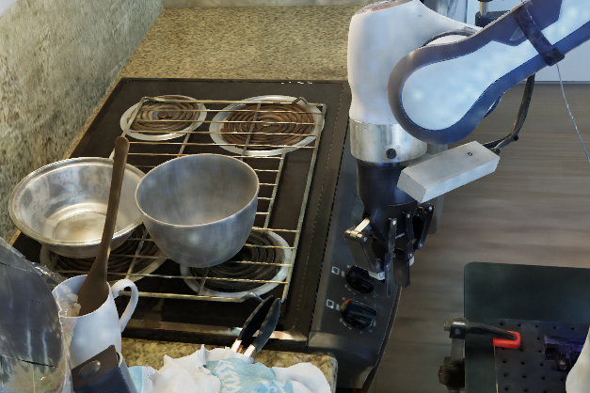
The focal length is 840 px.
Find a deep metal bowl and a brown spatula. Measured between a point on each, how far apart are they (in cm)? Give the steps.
Deep metal bowl: at (207, 225), depth ≈ 124.1 cm
Brown spatula: at (93, 290), depth ≈ 121.6 cm
Difference across the image ≈ 18.8 cm
Depth difference = 124.1 − 121.6 = 2.5 cm
Straight-line distance = √(difference across the image² + depth difference²) = √(18.8² + 2.5²) = 19.0 cm
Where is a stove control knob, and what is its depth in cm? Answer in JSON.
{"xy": [358, 315], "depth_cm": 127.4}
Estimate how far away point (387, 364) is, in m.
2.317
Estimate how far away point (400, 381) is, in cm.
226.3
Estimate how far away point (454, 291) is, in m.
2.522
